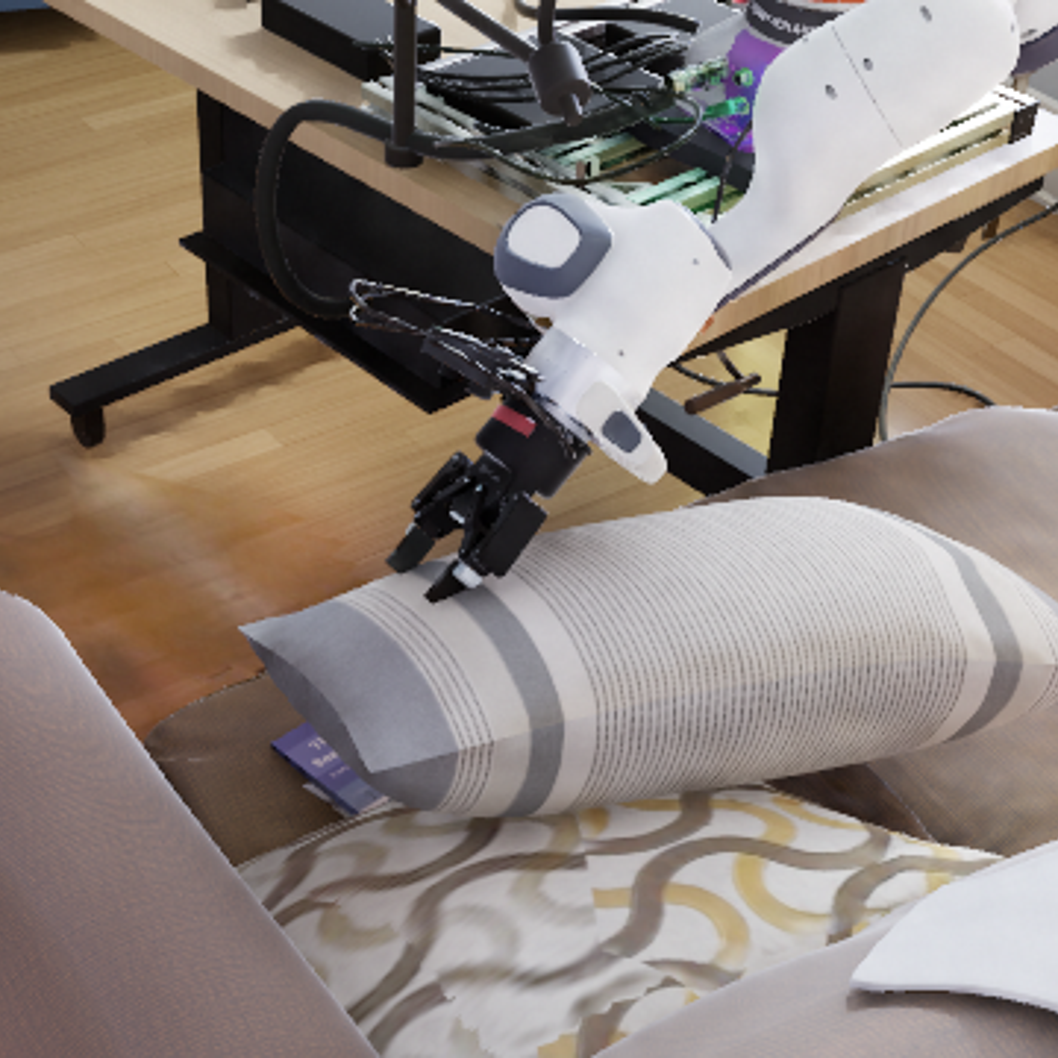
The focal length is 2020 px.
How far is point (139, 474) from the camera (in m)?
2.86
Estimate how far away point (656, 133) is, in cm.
194.1
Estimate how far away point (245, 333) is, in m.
2.93
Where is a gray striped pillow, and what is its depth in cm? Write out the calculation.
Pixel: (839, 589)
Edges: (303, 714), (1043, 591)
Apparent size = √((1043 − 303)² + (714 − 591)²) = 750 px
Physical size ≈ 56.6 cm
Distance = focal length × physical size / apparent size = 2020 × 56.6 / 750 = 152.4 cm
